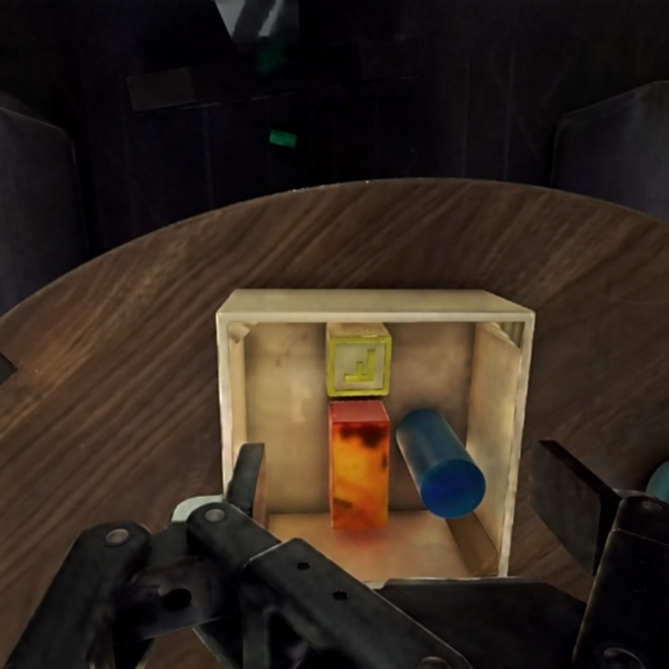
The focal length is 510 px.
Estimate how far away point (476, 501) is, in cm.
22.8
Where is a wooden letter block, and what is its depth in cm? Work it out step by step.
Position in the image: (361, 365)
Endpoints: (325, 359), (391, 359)
Apparent size = 391 - 325 = 66 px
Real size ≈ 3.1 cm
Depth = focal length · real size / apparent size = 510 · 3.1 / 66 = 24.0 cm
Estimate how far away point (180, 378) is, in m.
0.273
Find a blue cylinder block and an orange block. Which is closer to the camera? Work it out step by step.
Blue cylinder block: pixel (459, 483), depth ≈ 22.5 cm
Orange block: pixel (368, 460), depth ≈ 25.3 cm
Depths: 22.5 < 25.3
Answer: blue cylinder block
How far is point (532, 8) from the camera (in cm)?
118.0
